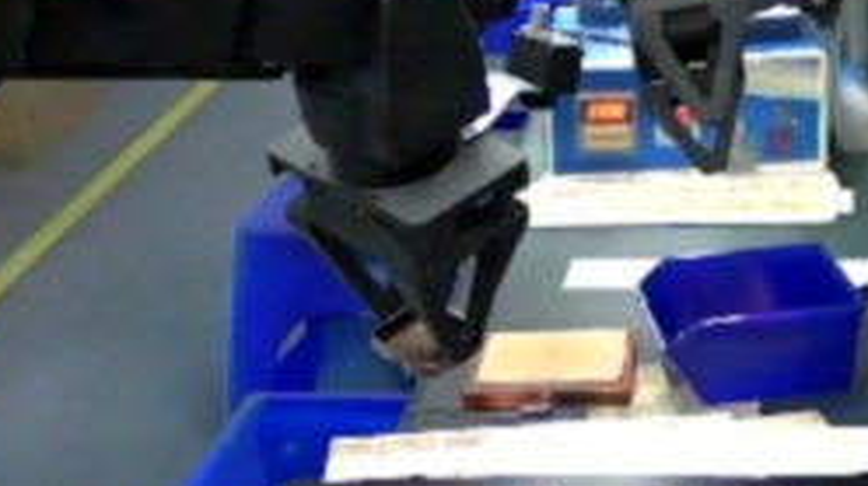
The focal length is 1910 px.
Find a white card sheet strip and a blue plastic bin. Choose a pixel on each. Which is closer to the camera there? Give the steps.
White card sheet strip: pixel (698, 442), depth ~ 113.4 cm
Blue plastic bin: pixel (803, 302), depth ~ 127.6 cm
Depths: 113.4 < 127.6
Answer: white card sheet strip
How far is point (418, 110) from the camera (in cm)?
75.7
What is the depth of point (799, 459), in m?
1.112
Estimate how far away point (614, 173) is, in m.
1.577
